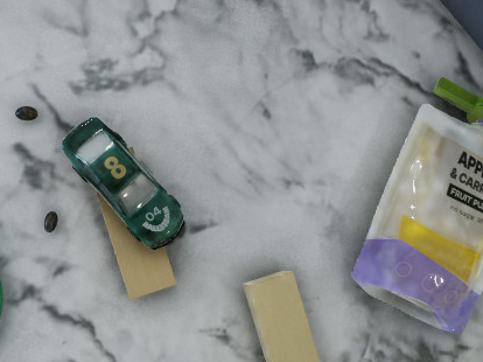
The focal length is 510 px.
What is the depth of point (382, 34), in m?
0.30
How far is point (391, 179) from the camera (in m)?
0.28
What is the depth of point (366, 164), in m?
0.29
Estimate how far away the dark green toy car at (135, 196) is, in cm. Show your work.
Physical span ≈ 7.3 cm
Edges: (74, 127), (173, 239)
Span in the image = √((173 − 74)² + (239 − 127)²) = 149 px
Distance from the camera = focal length × physical span ÷ span in the image = 510 × 7.3 ÷ 149 = 25.0 cm
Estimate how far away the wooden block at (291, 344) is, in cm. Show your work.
Physical span ≈ 2.7 cm
Edges: (263, 353), (312, 338)
Span in the image = √((312 − 263)² + (353 − 338)²) = 51 px
Distance from the camera = focal length × physical span ÷ span in the image = 510 × 2.7 ÷ 51 = 27.0 cm
